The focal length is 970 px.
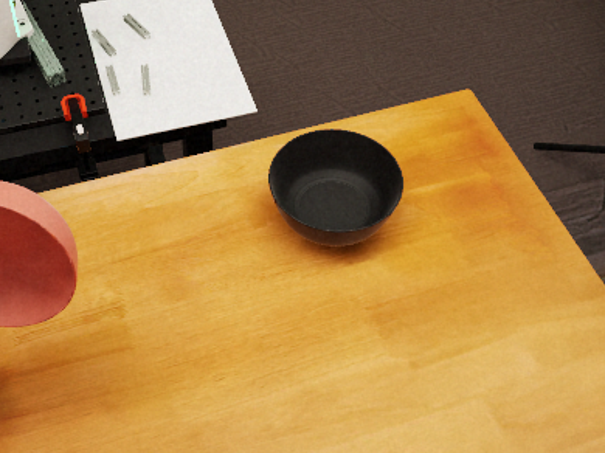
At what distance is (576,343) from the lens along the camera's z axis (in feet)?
3.807

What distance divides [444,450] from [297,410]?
0.537 feet

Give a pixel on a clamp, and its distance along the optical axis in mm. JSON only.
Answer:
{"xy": [86, 165], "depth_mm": 1305}

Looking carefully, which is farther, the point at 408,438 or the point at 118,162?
the point at 118,162

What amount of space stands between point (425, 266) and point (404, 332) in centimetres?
10.2

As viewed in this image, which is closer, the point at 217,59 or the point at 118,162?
the point at 217,59

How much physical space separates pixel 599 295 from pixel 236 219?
455 millimetres

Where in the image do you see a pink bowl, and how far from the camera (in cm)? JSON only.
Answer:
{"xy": [13, 261], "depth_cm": 98.9}

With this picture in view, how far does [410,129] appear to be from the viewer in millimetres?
1358

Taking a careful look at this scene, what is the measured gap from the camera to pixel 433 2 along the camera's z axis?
267.6 cm

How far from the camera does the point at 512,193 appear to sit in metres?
1.296

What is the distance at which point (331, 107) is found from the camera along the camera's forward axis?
94.85 inches

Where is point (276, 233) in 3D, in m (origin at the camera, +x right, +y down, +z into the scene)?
(-0.033, 0.008, 1.237)

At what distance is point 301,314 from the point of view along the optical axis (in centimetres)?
116.6

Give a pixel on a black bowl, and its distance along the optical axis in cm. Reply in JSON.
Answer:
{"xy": [348, 196], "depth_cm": 127.6}

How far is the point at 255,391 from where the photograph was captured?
43.35 inches

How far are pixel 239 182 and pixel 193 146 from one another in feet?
0.532

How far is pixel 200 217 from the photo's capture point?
124.6 centimetres

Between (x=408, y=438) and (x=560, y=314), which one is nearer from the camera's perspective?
(x=408, y=438)

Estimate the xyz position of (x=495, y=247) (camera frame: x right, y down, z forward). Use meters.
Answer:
(0.242, 0.025, 1.240)
